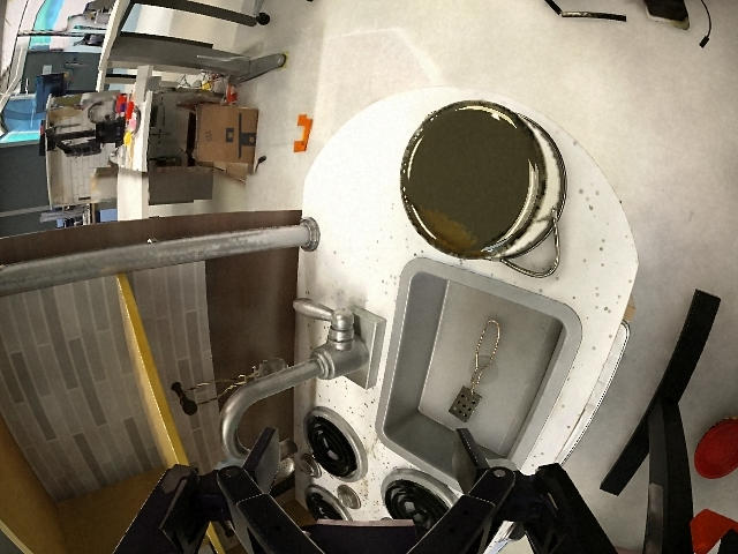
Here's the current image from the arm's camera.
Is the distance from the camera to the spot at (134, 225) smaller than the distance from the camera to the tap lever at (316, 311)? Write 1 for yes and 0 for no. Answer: 1
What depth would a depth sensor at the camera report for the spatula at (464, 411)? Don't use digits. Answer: Thirty-eight centimetres.
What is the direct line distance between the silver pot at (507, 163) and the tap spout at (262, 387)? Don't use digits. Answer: Twenty-seven centimetres.
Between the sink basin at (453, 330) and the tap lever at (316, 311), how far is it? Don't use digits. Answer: Sixteen centimetres.
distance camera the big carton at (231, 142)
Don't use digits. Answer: One hundred thirty-nine centimetres.
